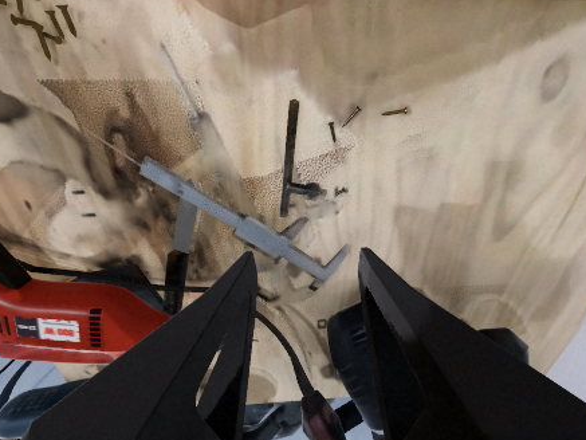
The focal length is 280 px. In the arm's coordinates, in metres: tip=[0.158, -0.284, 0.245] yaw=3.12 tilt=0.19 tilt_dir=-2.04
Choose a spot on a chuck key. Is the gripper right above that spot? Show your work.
Chuck key: at (290, 188)
Going straight down, the gripper lands at: (289, 154)
Offset right in the image ≈ -0.001 m
Offset up in the image ≈ -0.033 m
Image right, in the arm's axes = (cos(yaw), sin(yaw)) = (cos(3.12), sin(3.12)) = (-1.000, 0.022)
Image up, in the arm's axes = (-sin(yaw), cos(yaw)) = (-0.022, -1.000)
Move = offset right × image right + offset up × image up = -0.001 × (-1.000, 0.022) + (-0.033) × (-0.022, -1.000) = (0.002, 0.033) m
New position = tip + move = (0.158, -0.284) + (0.002, 0.033) = (0.160, -0.251) m
Length of the move = √(0.002² + 0.033²) = 0.033 m
Lined up (within 0.02 m)? 0.033 ≥ 0.02, so no
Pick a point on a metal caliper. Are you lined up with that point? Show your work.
Metal caliper: at (150, 169)
Going straight down, the gripper lands at: (289, 154)
Offset right in the image ≈ -0.129 m
Offset up in the image ≈ -0.006 m
Image right, in the arm's axes = (cos(yaw), sin(yaw)) = (cos(3.12), sin(3.12)) = (-1.000, 0.022)
Image up, in the arm's axes = (-sin(yaw), cos(yaw)) = (-0.022, -1.000)
Move = offset right × image right + offset up × image up = -0.129 × (-1.000, 0.022) + (-0.006) × (-0.022, -1.000) = (0.129, 0.003) m
New position = tip + move = (0.158, -0.284) + (0.129, 0.003) = (0.287, -0.281) m
Length of the move = √(0.129² + 0.003²) = 0.129 m
Lined up (within 0.02 m)? 0.129 ≥ 0.02, so no
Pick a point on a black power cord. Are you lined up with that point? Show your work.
Black power cord: at (146, 286)
Going straight down, the gripper lands at: (289, 154)
Offset right in the image ≈ -0.170 m
Offset up in the image ≈ -0.132 m
Image right, in the arm's axes = (cos(yaw), sin(yaw)) = (cos(3.12), sin(3.12)) = (-1.000, 0.022)
Image up, in the arm's axes = (-sin(yaw), cos(yaw)) = (-0.022, -1.000)
Move = offset right × image right + offset up × image up = -0.170 × (-1.000, 0.022) + (-0.132) × (-0.022, -1.000) = (0.173, 0.128) m
New position = tip + move = (0.158, -0.284) + (0.173, 0.128) = (0.331, -0.156) m
Length of the move = √(0.173² + 0.128²) = 0.215 m
Lined up (within 0.02 m)? 0.215 ≥ 0.02, so no
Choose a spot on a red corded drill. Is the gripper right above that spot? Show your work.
Red corded drill: at (36, 323)
Going straight down, the gripper lands at: (289, 154)
Offset right in the image ≈ -0.266 m
Offset up in the image ≈ -0.139 m
Image right, in the arm's axes = (cos(yaw), sin(yaw)) = (cos(3.12), sin(3.12)) = (-1.000, 0.022)
Image up, in the arm's axes = (-sin(yaw), cos(yaw)) = (-0.022, -1.000)
Move = offset right × image right + offset up × image up = -0.266 × (-1.000, 0.022) + (-0.139) × (-0.022, -1.000) = (0.269, 0.133) m
New position = tip + move = (0.158, -0.284) + (0.269, 0.133) = (0.427, -0.151) m
Length of the move = √(0.269² + 0.133²) = 0.300 m
Lined up (within 0.02 m)? 0.300 ≥ 0.02, so no
